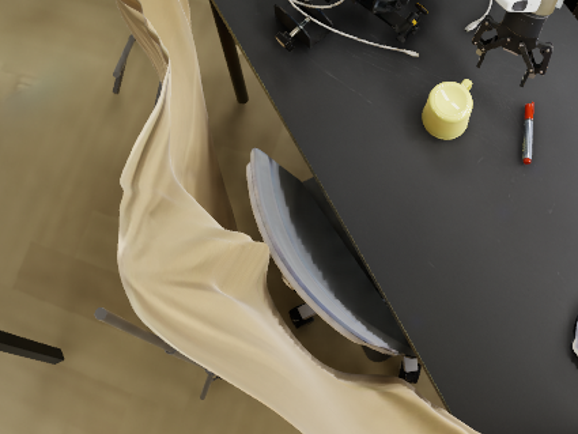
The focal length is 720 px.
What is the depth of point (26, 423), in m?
1.947
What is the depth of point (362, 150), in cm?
141.0
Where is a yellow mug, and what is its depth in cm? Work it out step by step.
Position in the image: (444, 119)
Endpoints: (438, 138), (455, 82)
Span in pixels = √((455 − 438)² + (138 − 82)²) = 59 px
Real span ≈ 11.7 cm
Depth = focal length × real span / span in pixels = 720 × 11.7 / 59 = 142.8 cm
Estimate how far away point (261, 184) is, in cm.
137.0
